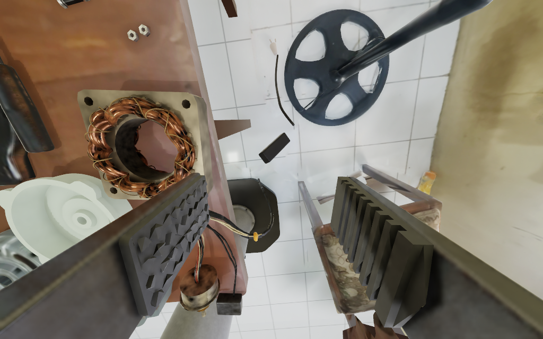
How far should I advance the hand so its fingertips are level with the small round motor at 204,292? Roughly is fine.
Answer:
3 in
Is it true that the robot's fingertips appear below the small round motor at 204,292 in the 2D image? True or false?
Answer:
false
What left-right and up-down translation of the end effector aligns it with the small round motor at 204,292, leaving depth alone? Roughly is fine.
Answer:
3 in left, 6 in down
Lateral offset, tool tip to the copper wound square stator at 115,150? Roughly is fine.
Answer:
5 in left
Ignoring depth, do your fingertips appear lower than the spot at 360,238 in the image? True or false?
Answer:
false
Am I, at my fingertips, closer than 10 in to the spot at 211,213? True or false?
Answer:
true
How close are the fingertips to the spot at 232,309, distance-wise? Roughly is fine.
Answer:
10 in
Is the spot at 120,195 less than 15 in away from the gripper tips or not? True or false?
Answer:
true
